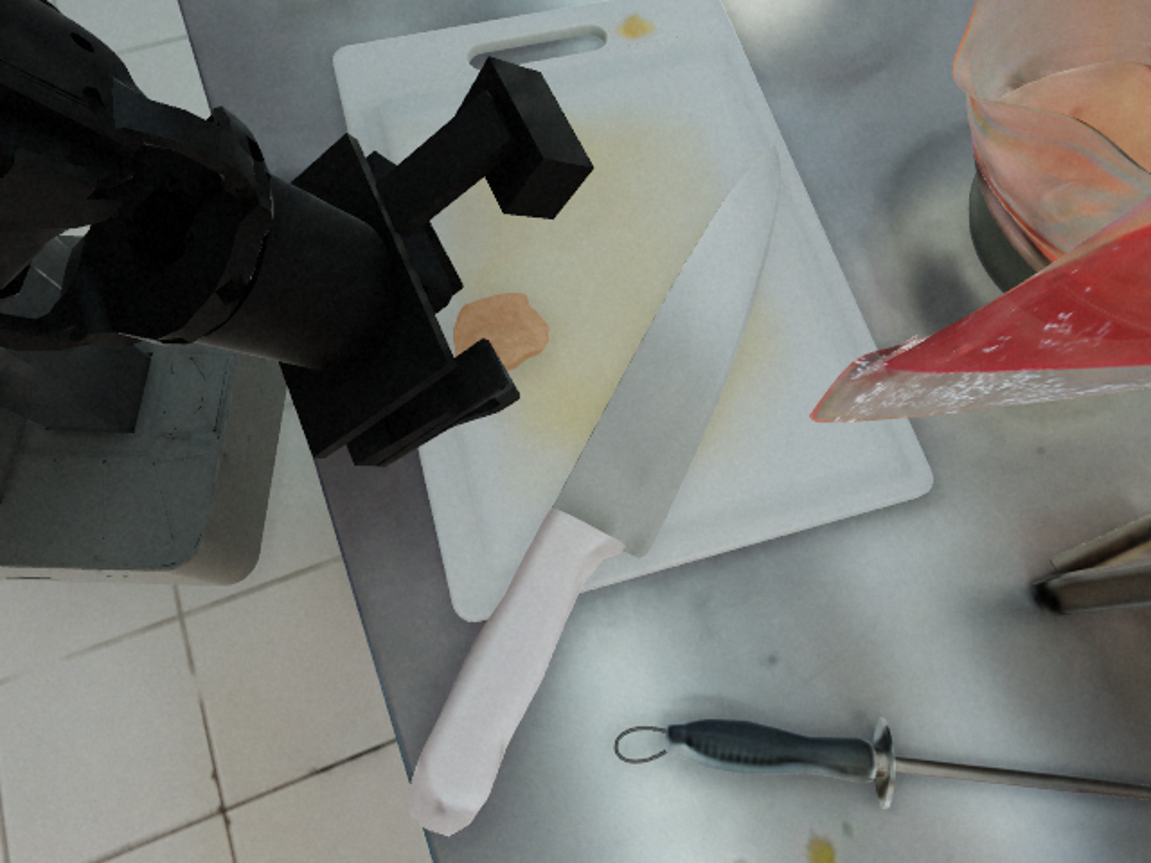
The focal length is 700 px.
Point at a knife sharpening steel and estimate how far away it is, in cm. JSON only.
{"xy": [758, 748], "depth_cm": 30.1}
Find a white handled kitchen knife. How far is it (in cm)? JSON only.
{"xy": [455, 754], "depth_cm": 29.0}
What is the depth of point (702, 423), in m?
0.35
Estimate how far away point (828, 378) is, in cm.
36.9
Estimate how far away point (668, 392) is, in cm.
35.8
